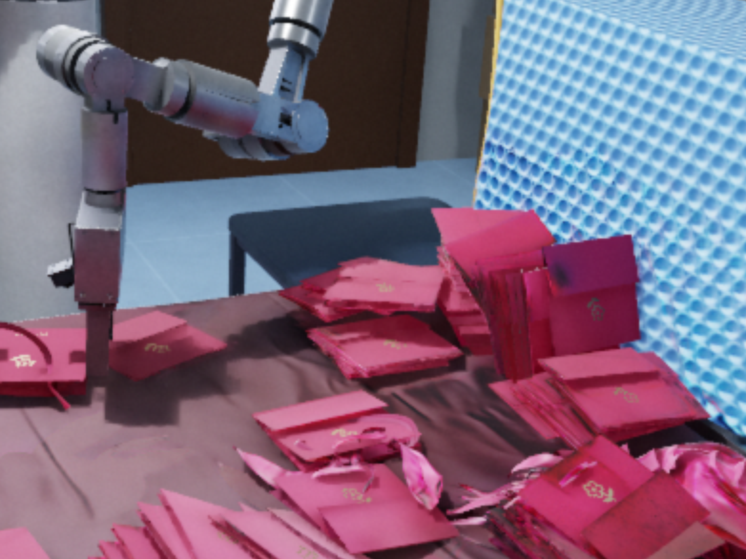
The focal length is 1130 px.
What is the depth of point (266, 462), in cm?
114.4
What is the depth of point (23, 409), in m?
1.219
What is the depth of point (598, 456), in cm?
109.3
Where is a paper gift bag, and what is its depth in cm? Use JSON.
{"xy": [2, 365], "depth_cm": 124.2}
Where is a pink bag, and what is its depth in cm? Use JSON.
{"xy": [331, 432], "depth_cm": 122.2}
